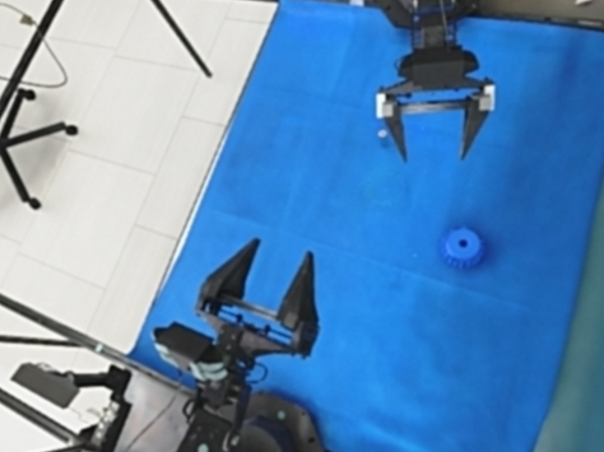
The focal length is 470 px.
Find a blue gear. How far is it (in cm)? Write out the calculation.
Pixel: (469, 240)
Endpoints: (443, 237), (481, 256)
Span in the image = √((481 − 443)² + (256 − 237)²) = 42 px
Actual span ≈ 6.7 cm
Depth = focal length × actual span ÷ span in the image = 470 × 6.7 ÷ 42 = 75.0 cm
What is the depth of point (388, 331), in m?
0.805
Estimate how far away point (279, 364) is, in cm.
84.1
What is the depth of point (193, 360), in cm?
44.1
